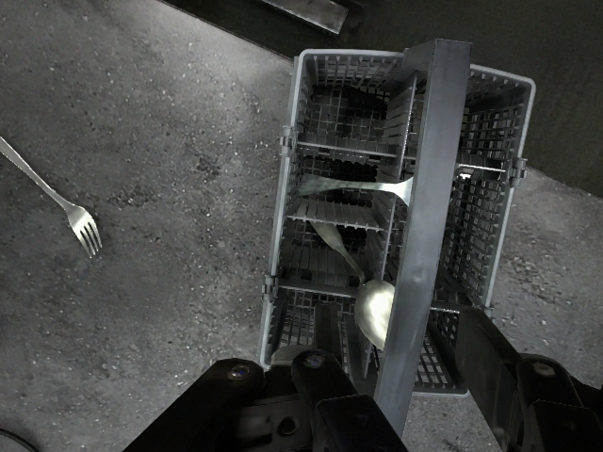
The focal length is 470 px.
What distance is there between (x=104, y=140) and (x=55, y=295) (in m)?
0.16

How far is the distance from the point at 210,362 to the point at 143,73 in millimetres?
276

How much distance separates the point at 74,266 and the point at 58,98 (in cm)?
15.5

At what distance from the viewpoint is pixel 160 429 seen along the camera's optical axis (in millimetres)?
91

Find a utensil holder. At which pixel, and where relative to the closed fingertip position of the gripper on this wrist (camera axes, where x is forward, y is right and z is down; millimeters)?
(426, 229), offset (46, 23, -35)

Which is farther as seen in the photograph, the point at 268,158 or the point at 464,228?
the point at 268,158

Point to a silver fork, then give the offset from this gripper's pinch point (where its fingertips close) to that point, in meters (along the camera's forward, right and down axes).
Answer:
(74, 212), offset (0.275, -0.243, -0.049)

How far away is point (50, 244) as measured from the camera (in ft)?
1.48

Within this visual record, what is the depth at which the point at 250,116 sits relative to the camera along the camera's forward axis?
421 mm

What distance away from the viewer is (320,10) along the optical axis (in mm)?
1214

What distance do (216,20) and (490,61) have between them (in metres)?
0.77

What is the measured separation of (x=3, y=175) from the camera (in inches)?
17.38

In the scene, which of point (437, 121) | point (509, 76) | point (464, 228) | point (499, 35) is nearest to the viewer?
point (437, 121)

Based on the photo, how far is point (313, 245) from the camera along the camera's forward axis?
0.43 meters

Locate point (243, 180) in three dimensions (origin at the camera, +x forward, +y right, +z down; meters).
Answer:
(0.431, -0.053, -0.042)

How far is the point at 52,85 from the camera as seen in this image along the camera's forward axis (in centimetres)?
42.5

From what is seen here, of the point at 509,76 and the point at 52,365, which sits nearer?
the point at 509,76

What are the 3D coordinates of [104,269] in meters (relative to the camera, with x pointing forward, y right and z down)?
(0.452, -0.188, 0.042)

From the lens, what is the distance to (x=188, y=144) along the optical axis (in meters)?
0.43
